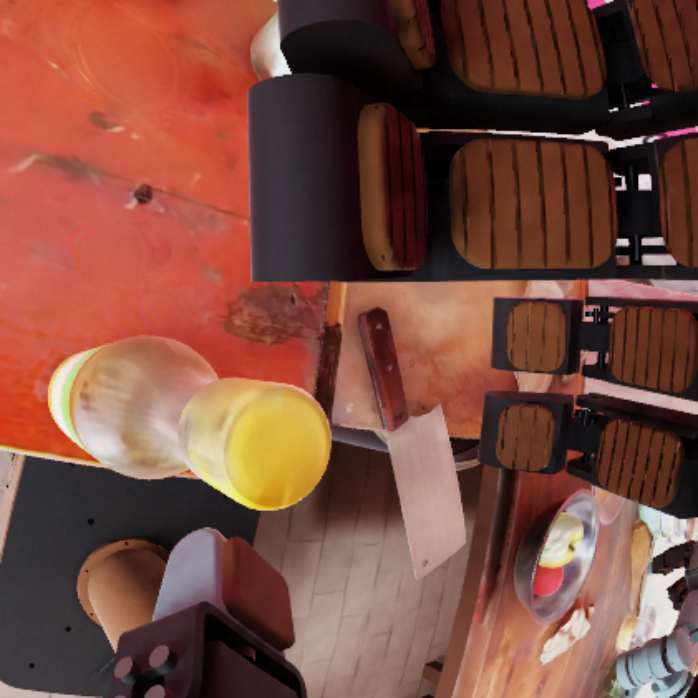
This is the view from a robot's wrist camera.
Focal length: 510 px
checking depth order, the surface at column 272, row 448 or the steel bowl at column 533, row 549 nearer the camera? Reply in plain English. In this photo, of the surface at column 272, row 448 and the steel bowl at column 533, row 549, the one closer to the camera is the surface at column 272, row 448.
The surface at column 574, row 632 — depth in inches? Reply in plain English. The distance from the camera to the surface at column 574, row 632 comes out to 33.8 in.
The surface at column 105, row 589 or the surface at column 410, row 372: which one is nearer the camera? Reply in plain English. For the surface at column 105, row 589 versus the surface at column 410, row 372, closer to the camera is the surface at column 410, row 372.
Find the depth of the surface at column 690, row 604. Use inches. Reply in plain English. In camera coordinates, the surface at column 690, row 604 has a depth of 24.3 in.
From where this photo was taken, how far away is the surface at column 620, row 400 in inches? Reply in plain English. The distance from the camera to the surface at column 620, row 400 comes out to 4.9 in.
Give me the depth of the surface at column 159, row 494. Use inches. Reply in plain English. The range from the camera to the surface at column 159, row 494 is 32.8 in.
